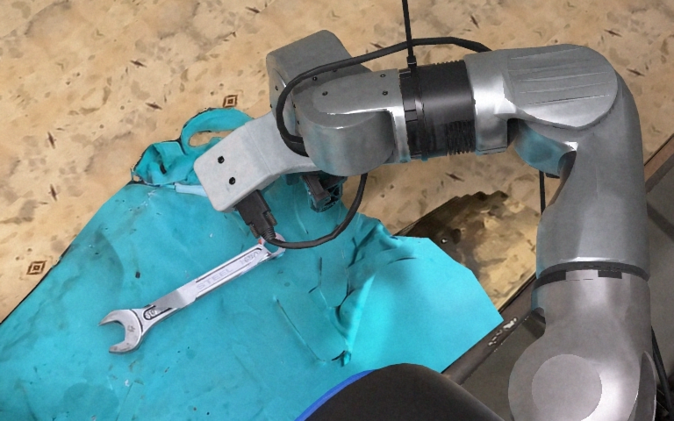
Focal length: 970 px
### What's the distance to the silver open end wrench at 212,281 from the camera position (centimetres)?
82.4 cm.

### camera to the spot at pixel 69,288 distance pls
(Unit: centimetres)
82.2 cm.

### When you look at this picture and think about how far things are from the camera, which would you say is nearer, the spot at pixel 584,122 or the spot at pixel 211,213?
The spot at pixel 584,122.

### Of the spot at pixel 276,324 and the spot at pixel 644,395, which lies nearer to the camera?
The spot at pixel 644,395.

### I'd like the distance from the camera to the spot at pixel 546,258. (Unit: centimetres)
56.1 cm.

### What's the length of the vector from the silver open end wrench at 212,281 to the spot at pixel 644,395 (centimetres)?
40.5 cm.

